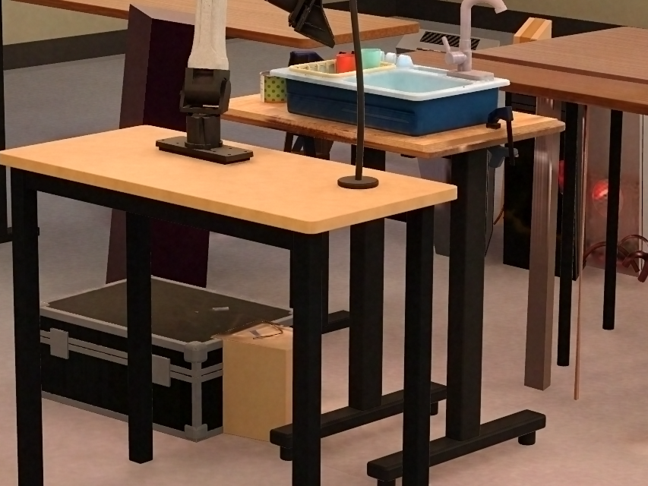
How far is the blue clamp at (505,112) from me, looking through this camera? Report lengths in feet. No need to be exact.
14 feet
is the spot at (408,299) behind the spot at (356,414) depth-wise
no
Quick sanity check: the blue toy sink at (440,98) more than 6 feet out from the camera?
yes
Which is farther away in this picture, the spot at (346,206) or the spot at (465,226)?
the spot at (465,226)
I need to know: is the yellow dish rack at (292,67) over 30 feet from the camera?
no
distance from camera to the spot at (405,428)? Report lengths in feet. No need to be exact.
13 feet
